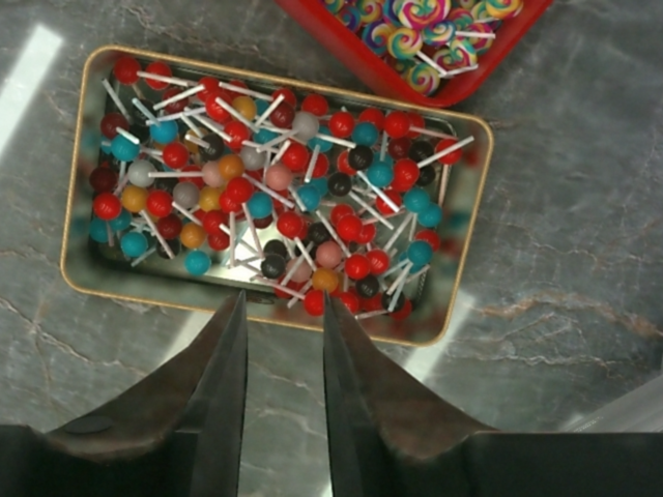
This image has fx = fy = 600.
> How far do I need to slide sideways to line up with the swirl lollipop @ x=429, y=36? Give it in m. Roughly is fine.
right: 0.07
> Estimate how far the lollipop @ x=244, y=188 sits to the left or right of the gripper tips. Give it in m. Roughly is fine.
left: 0.02
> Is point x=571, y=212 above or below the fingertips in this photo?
above
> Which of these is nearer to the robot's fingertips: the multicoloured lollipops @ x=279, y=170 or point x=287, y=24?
multicoloured lollipops @ x=279, y=170
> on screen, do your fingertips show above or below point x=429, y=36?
below
